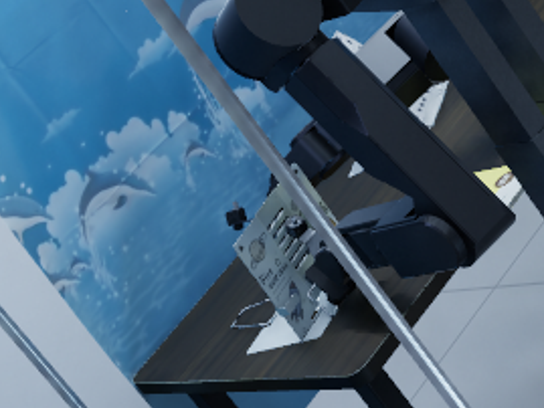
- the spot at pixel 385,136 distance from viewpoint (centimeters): 239
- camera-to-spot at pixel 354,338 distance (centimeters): 272
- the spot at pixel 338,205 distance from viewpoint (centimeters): 317
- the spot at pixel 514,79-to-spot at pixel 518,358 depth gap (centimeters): 143
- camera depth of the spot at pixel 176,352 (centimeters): 308
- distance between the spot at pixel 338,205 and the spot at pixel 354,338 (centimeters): 48
